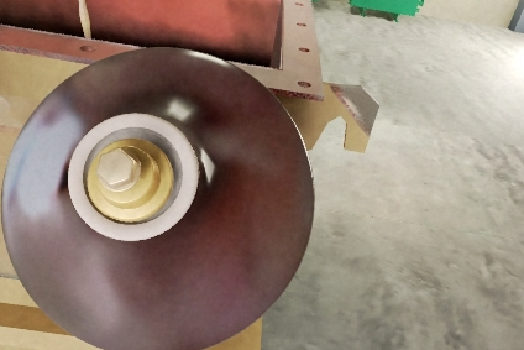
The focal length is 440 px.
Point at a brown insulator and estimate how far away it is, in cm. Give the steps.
Pixel: (242, 268)
Opposite edges: (1, 202), (315, 202)
Apparent span = 315 - 1 = 314 px
Actual span ~ 12.8 cm
Distance from the camera = focal length * actual span / apparent span = 440 * 12.8 / 314 = 17.9 cm
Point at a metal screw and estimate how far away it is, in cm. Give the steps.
Pixel: (122, 163)
Opposite edges: (96, 170), (140, 170)
Apparent span = 140 - 96 = 44 px
Actual span ~ 1.2 cm
Distance from the camera = focal length * actual span / apparent span = 440 * 1.2 / 44 = 12.0 cm
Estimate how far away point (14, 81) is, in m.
0.42
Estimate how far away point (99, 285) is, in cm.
16.5
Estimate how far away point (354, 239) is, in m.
1.51
